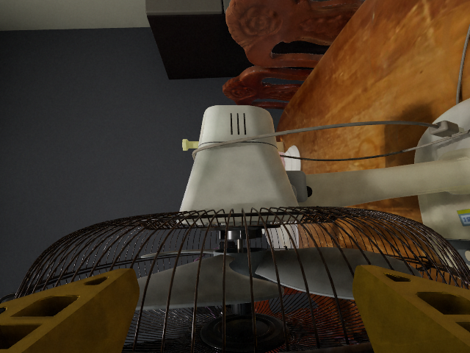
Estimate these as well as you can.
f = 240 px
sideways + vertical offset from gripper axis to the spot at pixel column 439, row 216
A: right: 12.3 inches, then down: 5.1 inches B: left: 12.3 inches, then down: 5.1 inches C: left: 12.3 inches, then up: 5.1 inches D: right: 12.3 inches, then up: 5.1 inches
A
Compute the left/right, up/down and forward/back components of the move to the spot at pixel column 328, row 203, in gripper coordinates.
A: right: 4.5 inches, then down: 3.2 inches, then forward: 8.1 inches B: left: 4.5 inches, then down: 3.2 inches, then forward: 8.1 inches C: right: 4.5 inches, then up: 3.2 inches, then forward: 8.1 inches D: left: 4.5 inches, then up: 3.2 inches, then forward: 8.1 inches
A
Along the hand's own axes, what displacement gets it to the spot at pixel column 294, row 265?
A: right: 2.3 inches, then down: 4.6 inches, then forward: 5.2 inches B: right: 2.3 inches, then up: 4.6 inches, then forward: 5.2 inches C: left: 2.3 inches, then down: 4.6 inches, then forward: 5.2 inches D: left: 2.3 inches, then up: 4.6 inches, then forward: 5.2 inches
A
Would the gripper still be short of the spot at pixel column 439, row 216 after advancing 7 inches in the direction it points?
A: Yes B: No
A
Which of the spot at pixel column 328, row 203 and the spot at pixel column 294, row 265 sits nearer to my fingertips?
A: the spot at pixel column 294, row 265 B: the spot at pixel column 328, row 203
A
